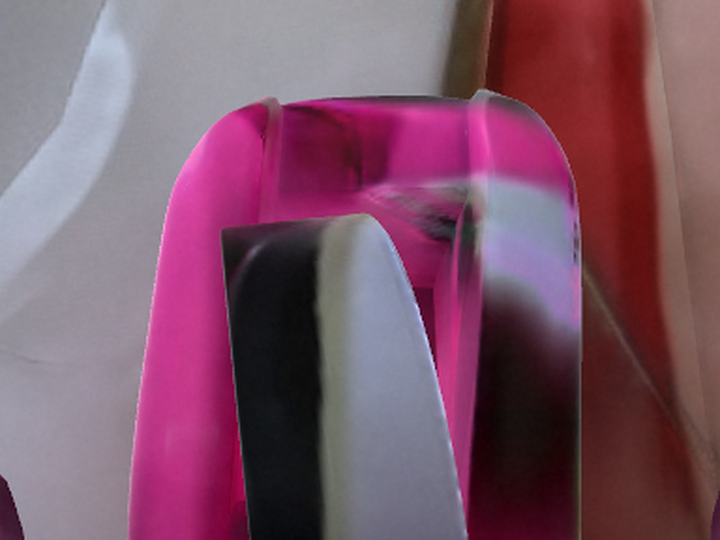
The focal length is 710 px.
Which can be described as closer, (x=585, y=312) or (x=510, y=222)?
(x=510, y=222)

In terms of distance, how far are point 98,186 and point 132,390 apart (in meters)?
0.060

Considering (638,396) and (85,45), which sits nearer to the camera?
(638,396)

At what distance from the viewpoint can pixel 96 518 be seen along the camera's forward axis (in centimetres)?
17.9

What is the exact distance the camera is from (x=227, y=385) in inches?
3.86

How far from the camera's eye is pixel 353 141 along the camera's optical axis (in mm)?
127

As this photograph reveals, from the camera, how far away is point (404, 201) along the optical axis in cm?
12.9

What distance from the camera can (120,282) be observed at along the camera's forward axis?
0.644ft

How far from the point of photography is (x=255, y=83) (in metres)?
0.212

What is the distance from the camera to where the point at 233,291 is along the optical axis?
0.077 meters

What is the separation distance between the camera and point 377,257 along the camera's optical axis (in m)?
0.075

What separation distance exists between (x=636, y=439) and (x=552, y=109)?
101mm

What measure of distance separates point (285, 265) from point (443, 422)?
26 mm

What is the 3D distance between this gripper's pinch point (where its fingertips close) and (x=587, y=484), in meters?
0.109

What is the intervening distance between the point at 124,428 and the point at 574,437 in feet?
0.417

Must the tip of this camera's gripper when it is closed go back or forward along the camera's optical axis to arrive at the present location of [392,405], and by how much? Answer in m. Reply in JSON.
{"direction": "back", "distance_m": 0.031}

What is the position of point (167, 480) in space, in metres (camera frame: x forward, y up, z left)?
(0.097, -0.029, 0.026)

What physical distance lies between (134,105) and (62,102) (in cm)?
2.1

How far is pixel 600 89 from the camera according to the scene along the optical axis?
22.0 cm

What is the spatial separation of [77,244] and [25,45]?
67 mm

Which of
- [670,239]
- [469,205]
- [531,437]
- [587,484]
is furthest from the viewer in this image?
[670,239]

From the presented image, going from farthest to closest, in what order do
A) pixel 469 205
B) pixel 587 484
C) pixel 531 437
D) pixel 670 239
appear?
pixel 670 239, pixel 587 484, pixel 469 205, pixel 531 437

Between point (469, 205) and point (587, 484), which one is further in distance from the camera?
point (587, 484)

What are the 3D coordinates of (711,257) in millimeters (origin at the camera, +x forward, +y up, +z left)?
(205, 4, -104)

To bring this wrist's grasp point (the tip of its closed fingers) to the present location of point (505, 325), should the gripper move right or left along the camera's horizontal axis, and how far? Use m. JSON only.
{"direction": "right", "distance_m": 0.020}

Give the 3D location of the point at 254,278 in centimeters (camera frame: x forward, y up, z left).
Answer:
(7.8, -0.1, 1.1)

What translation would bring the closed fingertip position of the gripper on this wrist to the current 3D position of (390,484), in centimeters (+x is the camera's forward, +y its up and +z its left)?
(-3.3, 1.4, -0.2)
